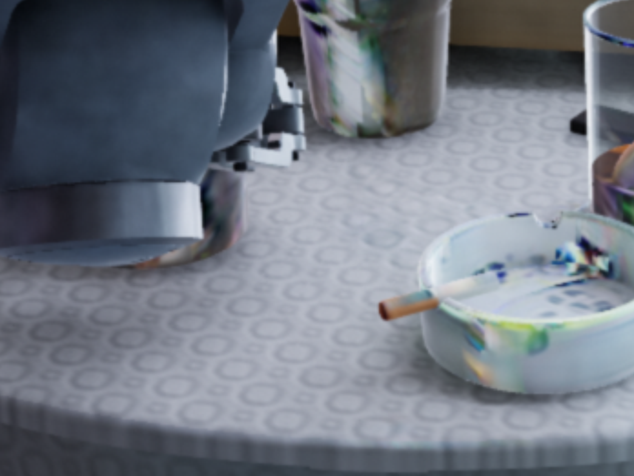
- Which is closer to the camera if you compare the point at <246, 61> and the white ashtray located at <596, 278>? Answer in JSON.
- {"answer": "point at <246, 61>"}
- How much larger is the depth of the cup located at <374, 11> than that of the point at <77, 108> (inches)? Answer in JSON.
- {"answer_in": 14.9}
- How long would a straight line from the white ashtray located at <596, 278> to the cup located at <374, 11> be (inches)? Answer in JSON.
- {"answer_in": 6.8}
- From the point at <77, 108>, how far is the point at <255, 163> (inches)? Answer in JSON.
- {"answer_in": 9.4}
- Estimate the camera's range to the point at <423, 124>. Give it in inches. Answer in JSON.
- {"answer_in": 40.0}
- farther from camera: the point at <347, 10> or the point at <255, 163>? Answer in JSON.
- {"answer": "point at <347, 10>"}
- How far back from the lens is the point at <469, 250> (inches)? Answer in JSON.
- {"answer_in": 34.2}
